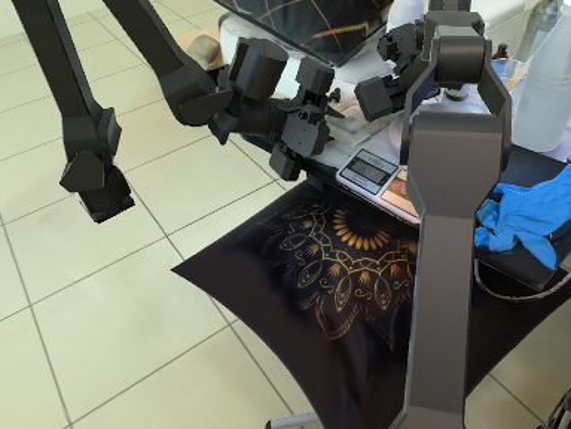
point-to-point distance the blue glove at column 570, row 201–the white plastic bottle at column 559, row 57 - 20.4 centimetres
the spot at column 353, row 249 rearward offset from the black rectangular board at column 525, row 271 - 13.5 centimetres
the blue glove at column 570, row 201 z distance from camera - 57.8 centimetres
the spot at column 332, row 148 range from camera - 74.8 centimetres
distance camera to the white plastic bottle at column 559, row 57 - 60.7 centimetres
